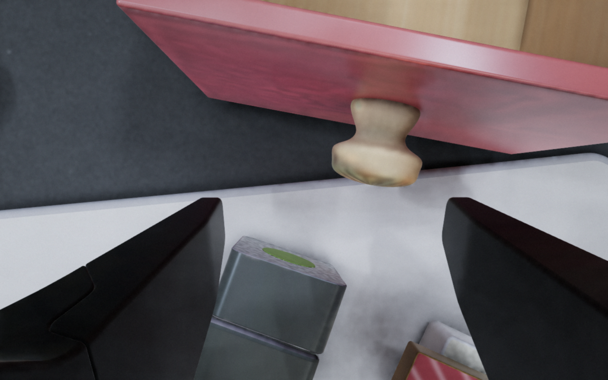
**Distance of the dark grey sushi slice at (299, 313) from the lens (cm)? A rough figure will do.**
14 centimeters

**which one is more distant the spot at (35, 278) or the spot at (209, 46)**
The spot at (35, 278)

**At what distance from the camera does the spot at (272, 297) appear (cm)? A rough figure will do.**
14 centimeters

